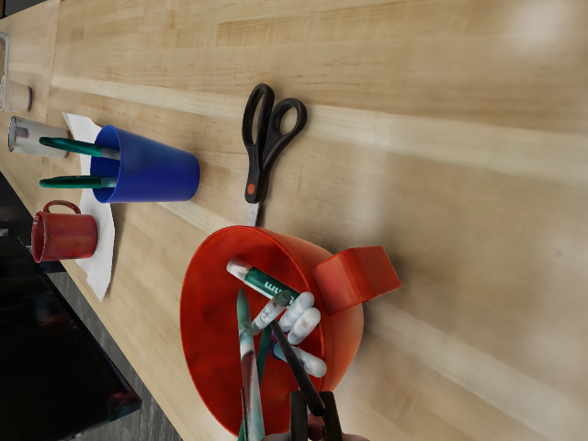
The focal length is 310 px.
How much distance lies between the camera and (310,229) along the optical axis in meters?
0.273

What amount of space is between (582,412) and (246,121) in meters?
0.314

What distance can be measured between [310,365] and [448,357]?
0.340 ft

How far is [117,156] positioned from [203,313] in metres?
0.212

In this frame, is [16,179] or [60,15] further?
[16,179]

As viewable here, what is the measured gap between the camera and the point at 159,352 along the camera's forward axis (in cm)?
42.8

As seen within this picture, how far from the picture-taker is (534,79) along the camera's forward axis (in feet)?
0.581

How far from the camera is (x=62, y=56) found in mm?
766

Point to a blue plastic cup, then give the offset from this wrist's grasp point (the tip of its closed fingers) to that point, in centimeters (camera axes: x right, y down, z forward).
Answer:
(169,174), offset (-14.4, -14.1, 19.4)

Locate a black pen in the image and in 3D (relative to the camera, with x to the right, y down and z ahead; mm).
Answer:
[294,363], at (0, 73, 161)

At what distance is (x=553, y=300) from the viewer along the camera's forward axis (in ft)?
0.554

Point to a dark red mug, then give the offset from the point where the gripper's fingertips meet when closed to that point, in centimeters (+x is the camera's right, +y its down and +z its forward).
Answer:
(72,228), offset (-39.0, -7.7, 39.1)

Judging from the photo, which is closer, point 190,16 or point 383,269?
point 383,269

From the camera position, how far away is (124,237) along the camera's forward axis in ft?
1.673

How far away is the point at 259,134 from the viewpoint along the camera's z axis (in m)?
0.295

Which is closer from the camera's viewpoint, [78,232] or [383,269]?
[383,269]

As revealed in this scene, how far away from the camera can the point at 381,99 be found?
23.5cm

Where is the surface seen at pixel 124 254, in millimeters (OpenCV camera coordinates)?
(-274, 54, 508)

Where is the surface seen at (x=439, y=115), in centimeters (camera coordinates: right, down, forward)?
(9.7, -7.0, 20.9)

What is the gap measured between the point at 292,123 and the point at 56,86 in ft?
2.670
